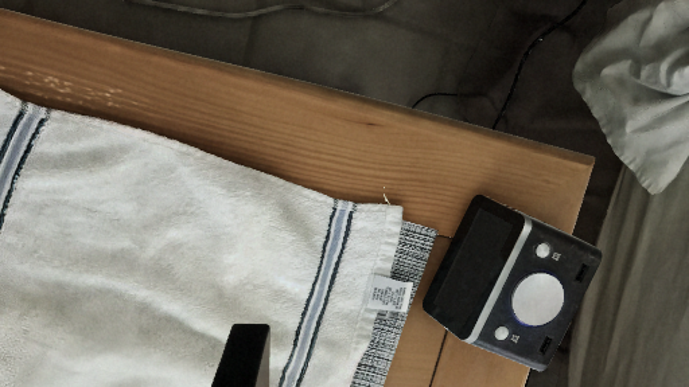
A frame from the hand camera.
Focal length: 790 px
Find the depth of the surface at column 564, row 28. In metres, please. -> Roughly 1.066 m.
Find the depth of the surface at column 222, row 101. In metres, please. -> Roughly 0.538 m.
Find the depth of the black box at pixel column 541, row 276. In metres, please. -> Roughly 0.545 m.
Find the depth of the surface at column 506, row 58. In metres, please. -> Roughly 1.178 m.
